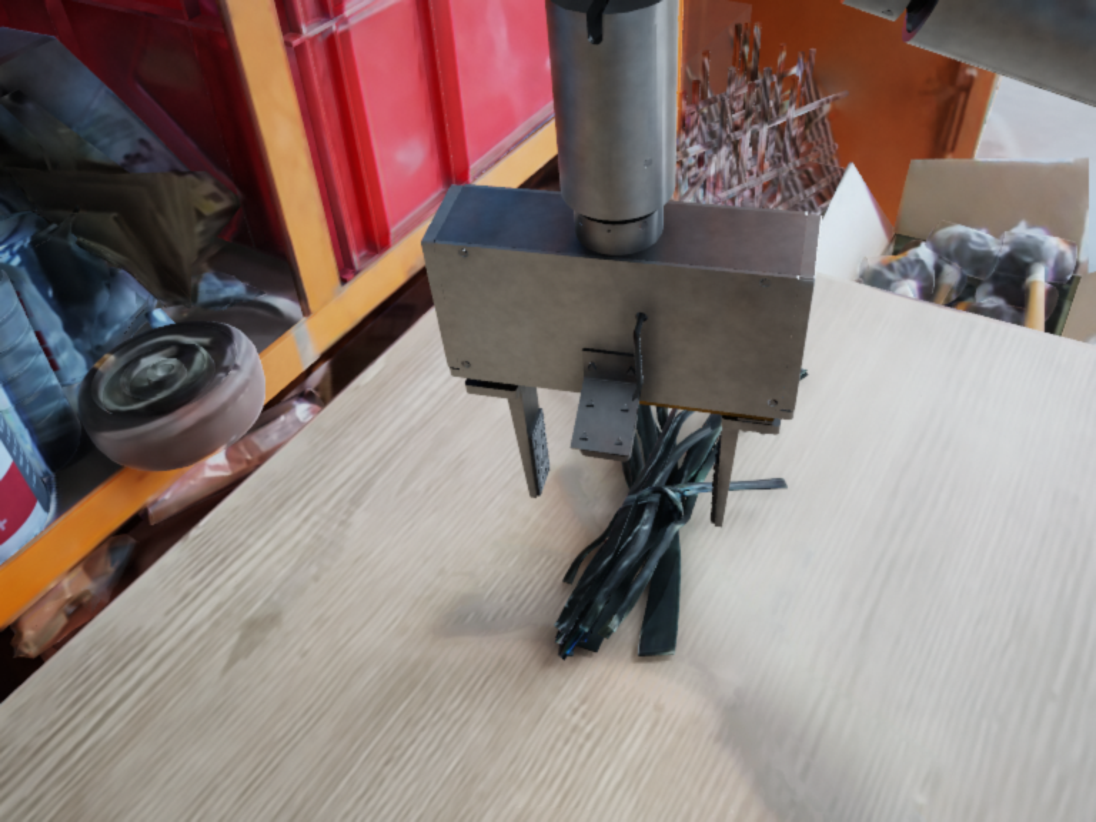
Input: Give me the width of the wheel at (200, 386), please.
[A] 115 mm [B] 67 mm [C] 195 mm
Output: A
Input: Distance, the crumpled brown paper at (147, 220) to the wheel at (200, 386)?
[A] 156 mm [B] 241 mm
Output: A
